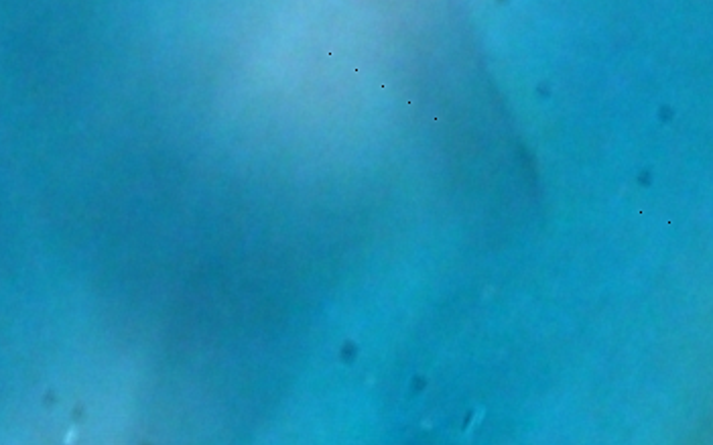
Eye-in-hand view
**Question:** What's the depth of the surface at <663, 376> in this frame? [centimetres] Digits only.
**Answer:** 13.7

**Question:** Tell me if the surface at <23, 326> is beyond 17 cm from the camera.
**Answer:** Nope.

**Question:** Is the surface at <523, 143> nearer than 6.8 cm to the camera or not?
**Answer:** Nope.

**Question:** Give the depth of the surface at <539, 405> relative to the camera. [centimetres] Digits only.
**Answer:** 13.6

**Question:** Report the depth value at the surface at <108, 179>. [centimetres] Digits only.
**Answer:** 12.9

